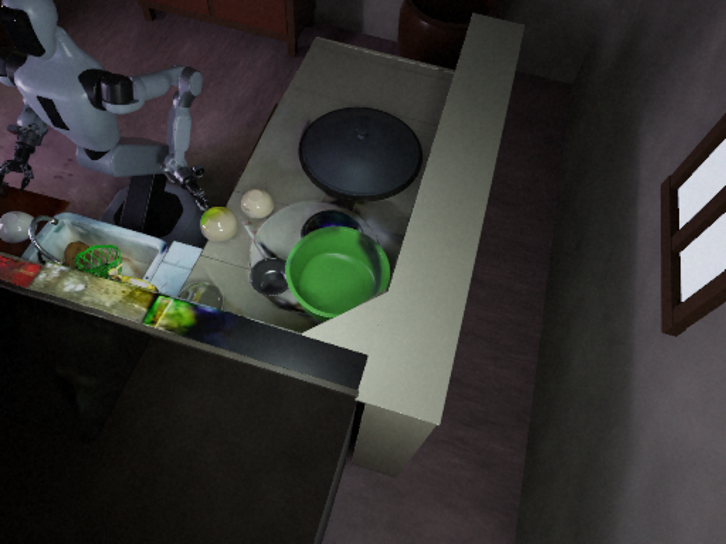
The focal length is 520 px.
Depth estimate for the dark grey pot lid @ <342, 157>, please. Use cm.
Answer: 226
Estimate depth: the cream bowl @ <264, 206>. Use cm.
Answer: 215
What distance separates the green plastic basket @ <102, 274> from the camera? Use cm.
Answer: 189
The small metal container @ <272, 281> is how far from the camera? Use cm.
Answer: 200
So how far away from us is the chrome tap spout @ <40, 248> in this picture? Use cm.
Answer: 176
